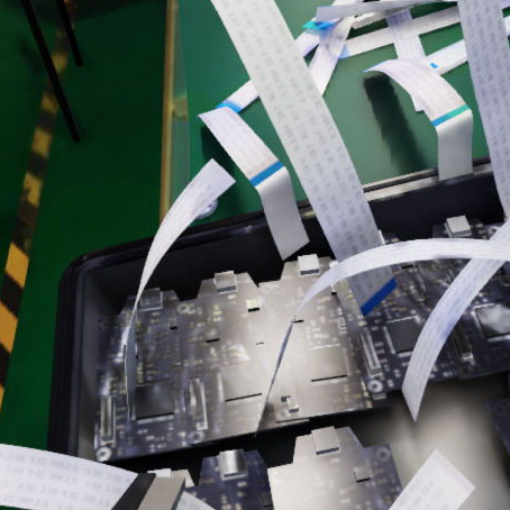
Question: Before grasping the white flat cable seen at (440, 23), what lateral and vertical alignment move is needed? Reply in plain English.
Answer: I'd say 6 cm right and 17 cm up.

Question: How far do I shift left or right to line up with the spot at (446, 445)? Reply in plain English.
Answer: About 4 cm right, I think.

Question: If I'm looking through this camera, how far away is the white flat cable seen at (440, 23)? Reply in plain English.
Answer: Somewhere near 39 cm.

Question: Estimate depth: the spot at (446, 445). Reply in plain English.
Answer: 25 cm or so.

